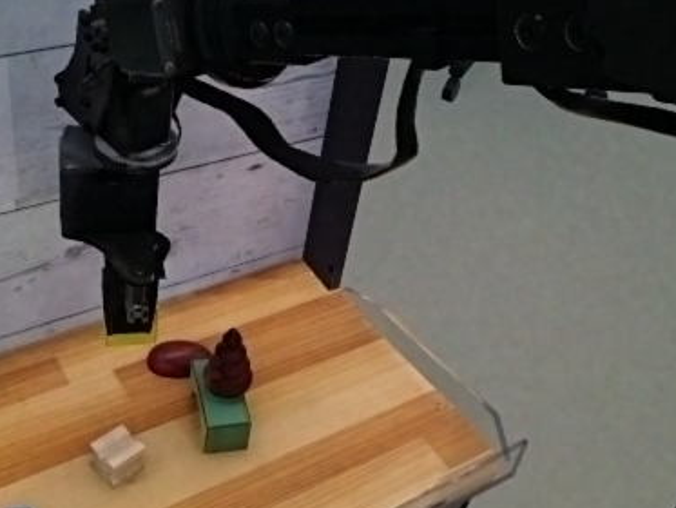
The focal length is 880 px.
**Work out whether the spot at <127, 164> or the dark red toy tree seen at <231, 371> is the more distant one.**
The dark red toy tree seen at <231, 371>

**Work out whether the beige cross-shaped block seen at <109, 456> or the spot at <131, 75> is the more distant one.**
The beige cross-shaped block seen at <109, 456>

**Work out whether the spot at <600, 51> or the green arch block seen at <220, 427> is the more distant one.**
The green arch block seen at <220, 427>

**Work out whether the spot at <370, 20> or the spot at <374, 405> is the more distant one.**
The spot at <374, 405>

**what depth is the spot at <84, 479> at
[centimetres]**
54.1cm

